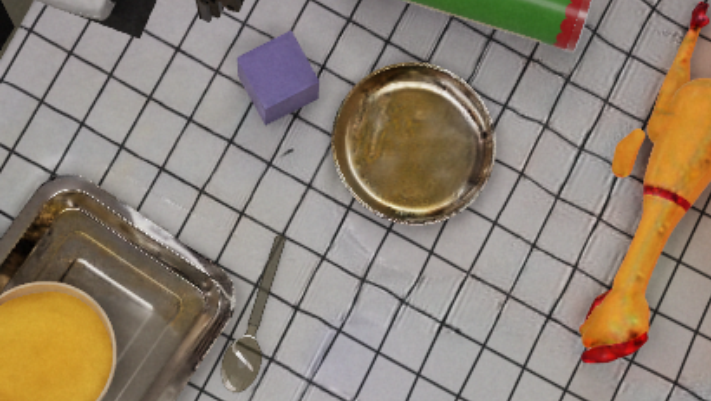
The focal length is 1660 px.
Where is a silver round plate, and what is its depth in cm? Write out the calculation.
Pixel: (432, 134)
Opposite edges: (331, 144), (495, 144)
Size in pixels = 495 - 331 = 164 px
Physical size ≈ 13.9 cm
Depth = focal length · physical size / size in pixels = 1660 · 13.9 / 164 = 140.7 cm
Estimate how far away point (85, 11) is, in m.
0.897
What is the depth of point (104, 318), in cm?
130.1
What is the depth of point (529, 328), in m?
1.390
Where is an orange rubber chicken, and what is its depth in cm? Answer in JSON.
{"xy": [609, 332], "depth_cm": 135.8}
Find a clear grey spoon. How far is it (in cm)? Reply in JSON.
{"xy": [248, 363], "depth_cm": 136.1}
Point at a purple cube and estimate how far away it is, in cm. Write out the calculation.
Pixel: (264, 77)
Opposite edges: (248, 93), (309, 62)
Size in pixels = √((309 - 248)² + (93 - 62)²) = 68 px
Physical size ≈ 6.0 cm
Depth = focal length · physical size / size in pixels = 1660 · 6.0 / 68 = 146.5 cm
